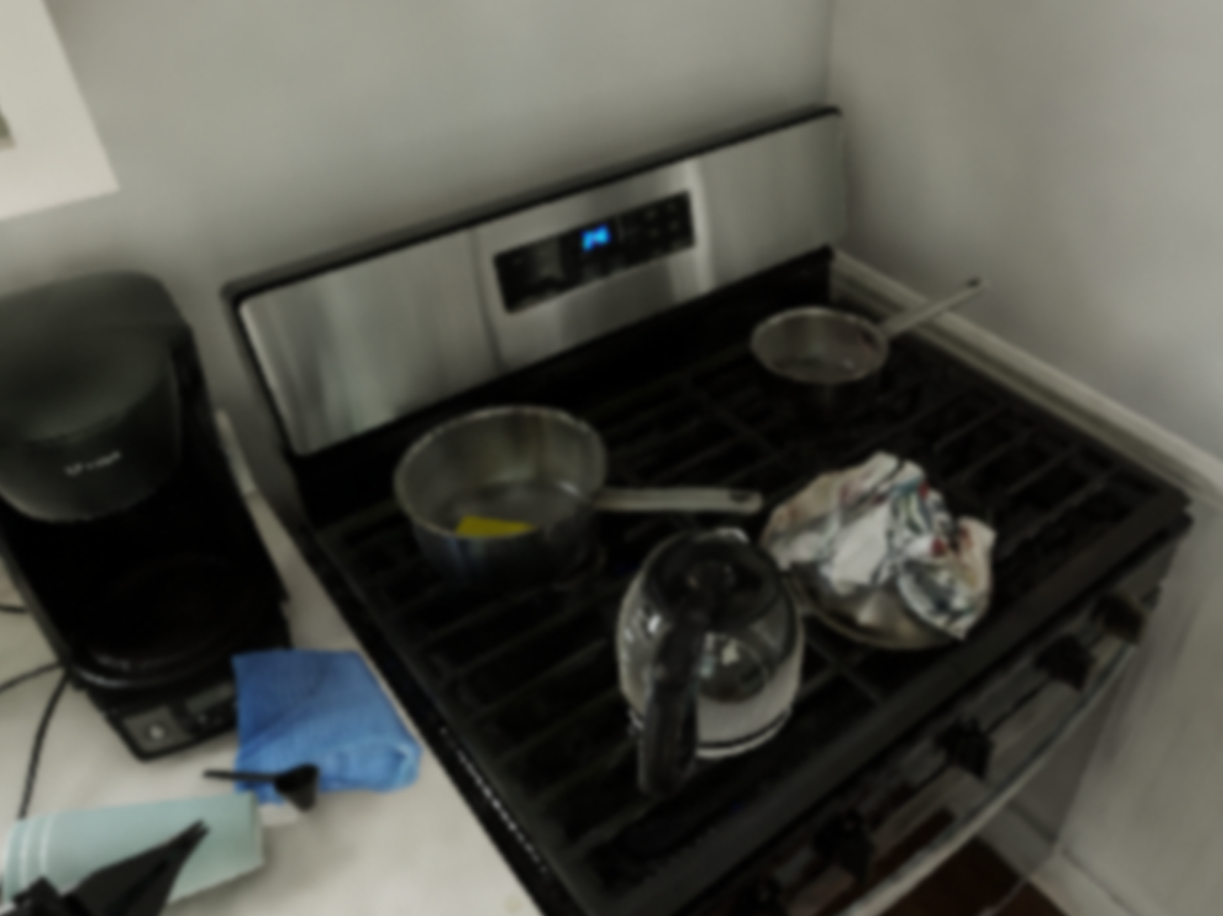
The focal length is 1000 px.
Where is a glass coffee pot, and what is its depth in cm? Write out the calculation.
Pixel: (695, 627)
Opposite edges: (689, 532), (729, 754)
Size in the image = √((729 - 689)² + (754 - 532)²) = 226 px
Physical size ≈ 17.8 cm
Depth = focal length · physical size / size in the image = 1000 · 17.8 / 226 = 78.8 cm
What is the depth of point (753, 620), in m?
0.741
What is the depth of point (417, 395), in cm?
101.9
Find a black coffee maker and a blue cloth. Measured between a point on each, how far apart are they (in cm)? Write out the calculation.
Black coffee maker: at (172, 553), depth ≈ 95.3 cm
Blue cloth: at (375, 753), depth ≈ 84.5 cm
Gap across the image ≈ 28.1 cm
Depth gap = 95.3 - 84.5 = 10.8 cm
Distance = √(gap across the image² + depth gap²) = √(28.1² + 10.8²) = 30.1 cm
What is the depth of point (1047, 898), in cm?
169.9
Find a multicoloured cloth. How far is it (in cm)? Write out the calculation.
Pixel: (876, 533)
Opposite edges: (798, 493), (986, 587)
Size in the image = √((986 - 798)² + (587 - 493)²) = 210 px
Physical size ≈ 19.8 cm
Depth = focal length · physical size / size in the image = 1000 · 19.8 / 210 = 94.3 cm
